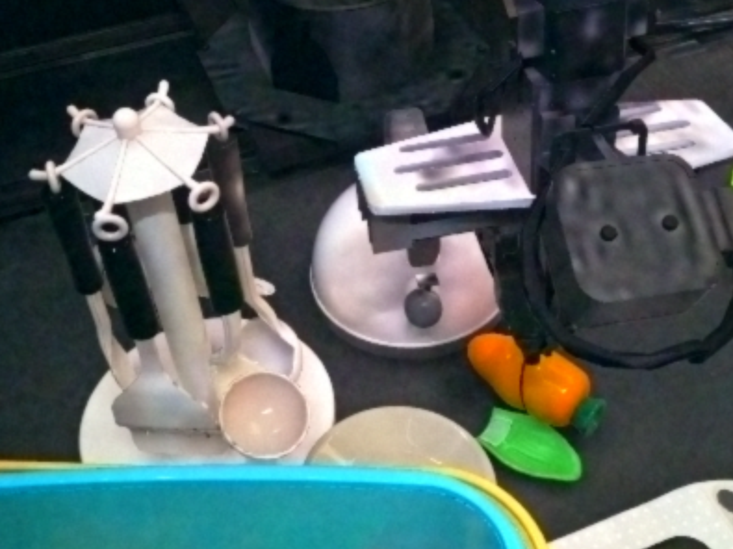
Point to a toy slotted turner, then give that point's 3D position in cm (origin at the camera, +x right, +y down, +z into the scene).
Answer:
(151, 414), at (-10.0, 6.5, 46.4)

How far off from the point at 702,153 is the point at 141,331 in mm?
241

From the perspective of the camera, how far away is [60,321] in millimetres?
607

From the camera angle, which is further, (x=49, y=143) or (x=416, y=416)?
(x=49, y=143)

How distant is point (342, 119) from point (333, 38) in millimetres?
56

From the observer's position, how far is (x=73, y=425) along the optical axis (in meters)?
0.553

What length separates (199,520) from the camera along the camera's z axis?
384 millimetres

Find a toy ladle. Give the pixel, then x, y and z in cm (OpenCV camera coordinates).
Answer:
(268, 429), at (-4.9, 7.7, 49.4)

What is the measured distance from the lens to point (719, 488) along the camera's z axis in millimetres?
467

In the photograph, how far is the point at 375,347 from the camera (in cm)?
56.9

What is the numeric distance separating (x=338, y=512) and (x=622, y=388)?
23.3cm

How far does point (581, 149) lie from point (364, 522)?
163 mm

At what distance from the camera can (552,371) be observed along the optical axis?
0.514 metres

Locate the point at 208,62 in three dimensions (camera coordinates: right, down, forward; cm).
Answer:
(-11.7, -15.8, 72.8)

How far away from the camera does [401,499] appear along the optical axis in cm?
37.0

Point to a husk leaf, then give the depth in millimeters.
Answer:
(553,459), 516 millimeters

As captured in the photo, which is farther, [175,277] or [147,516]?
[175,277]

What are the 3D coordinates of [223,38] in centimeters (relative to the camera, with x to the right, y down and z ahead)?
(-10.9, -18.1, 75.0)

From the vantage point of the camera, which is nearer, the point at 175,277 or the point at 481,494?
the point at 481,494

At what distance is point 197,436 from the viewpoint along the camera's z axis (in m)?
0.497
